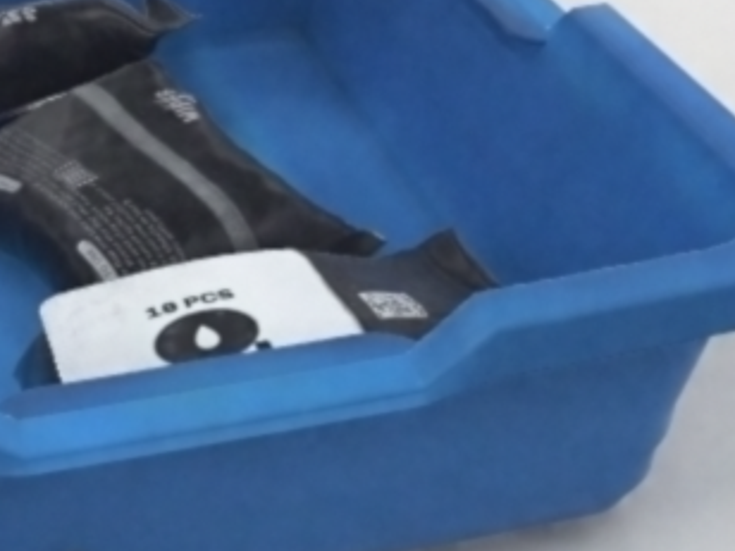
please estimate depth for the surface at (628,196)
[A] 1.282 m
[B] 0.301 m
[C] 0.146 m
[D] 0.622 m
B

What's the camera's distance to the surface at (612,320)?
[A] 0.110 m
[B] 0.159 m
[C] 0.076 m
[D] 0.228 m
D

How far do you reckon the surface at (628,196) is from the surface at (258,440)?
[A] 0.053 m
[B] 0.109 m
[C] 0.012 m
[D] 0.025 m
B

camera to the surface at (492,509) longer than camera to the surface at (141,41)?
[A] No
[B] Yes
A

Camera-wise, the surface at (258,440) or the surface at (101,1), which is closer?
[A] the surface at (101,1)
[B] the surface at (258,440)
B

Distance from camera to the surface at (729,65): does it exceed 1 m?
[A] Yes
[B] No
B

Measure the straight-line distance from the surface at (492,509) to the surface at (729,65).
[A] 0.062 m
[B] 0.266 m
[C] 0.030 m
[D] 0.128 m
B

